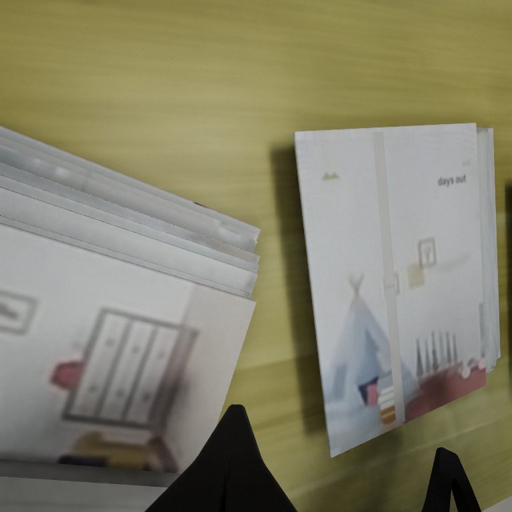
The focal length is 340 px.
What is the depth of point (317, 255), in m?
0.175
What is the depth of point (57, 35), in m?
0.149
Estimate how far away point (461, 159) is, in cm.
20.9
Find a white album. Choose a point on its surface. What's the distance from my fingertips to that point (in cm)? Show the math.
Where the fingertips would meet: at (237, 419), depth ≈ 11.2 cm
White album: at (427, 204), depth ≈ 20.1 cm
Forward = object depth − fingertip depth = 20.1 − 11.2 = 8.9 cm
Right of the fingertips ≈ 10.7 cm
Down from the fingertips ≈ -8.4 cm
Straight-line distance = √(forward² + right² + down²) = √(8.9² + 10.7² + (-8.4)²) = 16.3 cm
